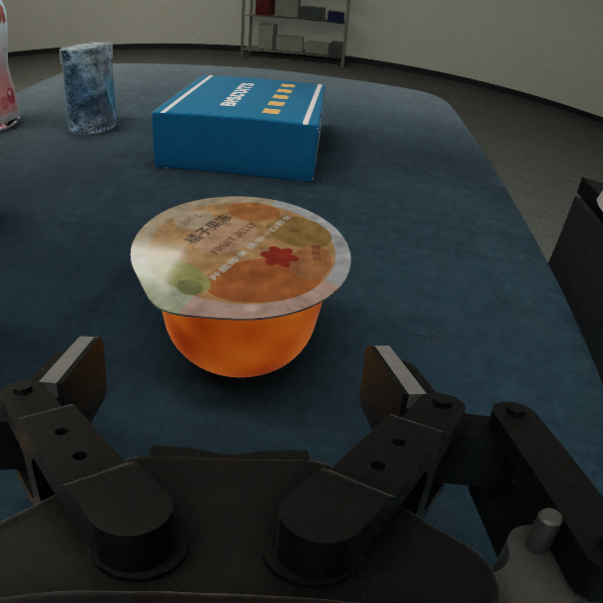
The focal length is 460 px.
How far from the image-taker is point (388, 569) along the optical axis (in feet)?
0.190

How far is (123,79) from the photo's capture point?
0.656 metres

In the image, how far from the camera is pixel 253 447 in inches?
6.89

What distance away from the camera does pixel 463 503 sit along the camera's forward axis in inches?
6.43

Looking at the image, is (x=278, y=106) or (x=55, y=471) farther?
(x=278, y=106)

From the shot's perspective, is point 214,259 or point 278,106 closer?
point 214,259

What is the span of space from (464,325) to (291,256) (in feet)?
0.400

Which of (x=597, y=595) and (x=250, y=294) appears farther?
(x=250, y=294)

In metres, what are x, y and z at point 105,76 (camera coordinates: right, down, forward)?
(-0.197, -0.235, 0.406)

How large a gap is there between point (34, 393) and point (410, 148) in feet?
1.533

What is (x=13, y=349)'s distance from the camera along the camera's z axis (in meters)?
0.194

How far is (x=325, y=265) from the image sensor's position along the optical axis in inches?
7.07

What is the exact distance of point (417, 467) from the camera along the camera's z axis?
74 millimetres

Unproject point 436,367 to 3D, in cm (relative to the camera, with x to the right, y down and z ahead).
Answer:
(6.7, 3.3, 22.1)

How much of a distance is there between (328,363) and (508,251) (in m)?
0.192

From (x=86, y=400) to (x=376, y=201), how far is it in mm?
289

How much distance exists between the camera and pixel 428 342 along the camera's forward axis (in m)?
0.235
